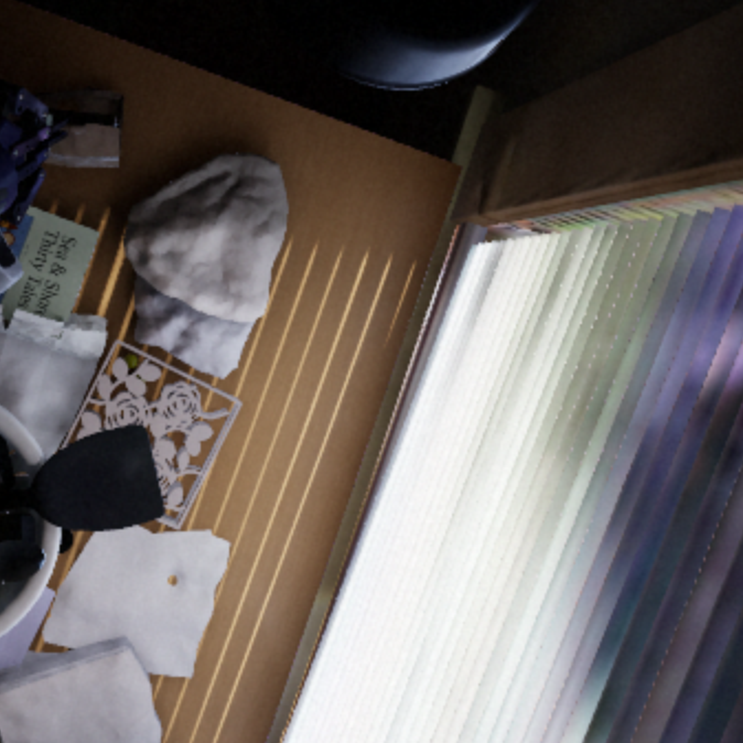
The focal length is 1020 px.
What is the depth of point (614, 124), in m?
0.81
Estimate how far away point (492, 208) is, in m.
1.02
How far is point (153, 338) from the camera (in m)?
1.06
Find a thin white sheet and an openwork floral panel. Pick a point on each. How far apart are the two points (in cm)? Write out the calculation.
Thin white sheet: at (111, 574), depth ≈ 111.5 cm
Openwork floral panel: at (151, 373), depth ≈ 106.6 cm
Gap in the image plane ≈ 22.4 cm
Depth gap = 111.5 - 106.6 = 4.9 cm
Straight-line distance = √(gap in the image plane² + depth gap²) = √(22.4² + 4.9²) = 22.9 cm
